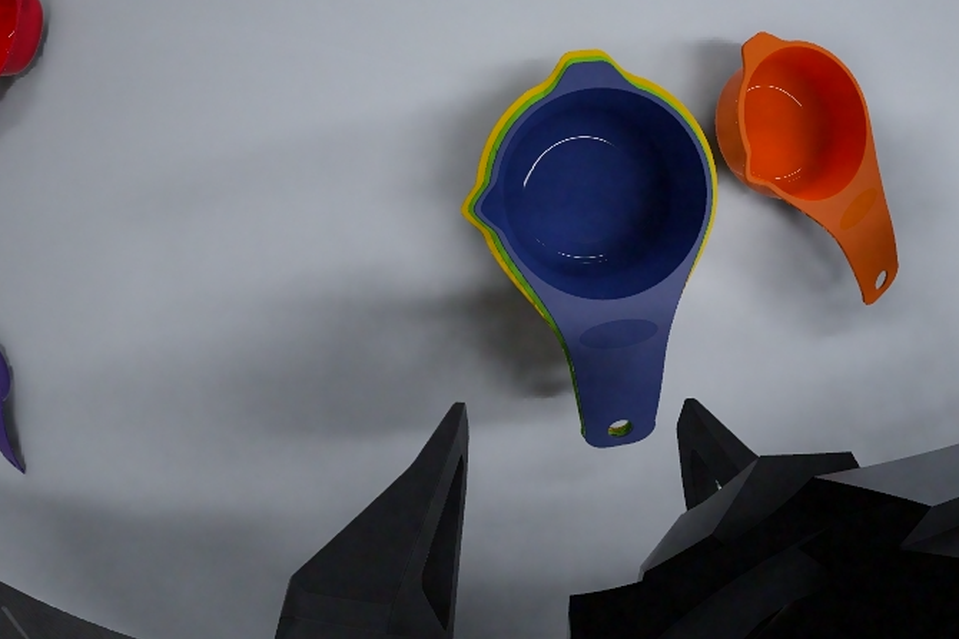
To be level with the dark blue measuring cup at 634,194, the gripper must still advance 94 millimetres.
Comparing pixel 178,115 with the yellow measuring cup at 490,244, the fingertips are nearer to the yellow measuring cup at 490,244.
The approach depth from the fingertips to the orange measuring cup at 800,109 is about 126 millimetres.
To center on the red measuring cup at 27,46, the arm must translate left.
The horizontal offset in the image from the tool tip to the orange measuring cup at 800,109 is 121 millimetres to the right.
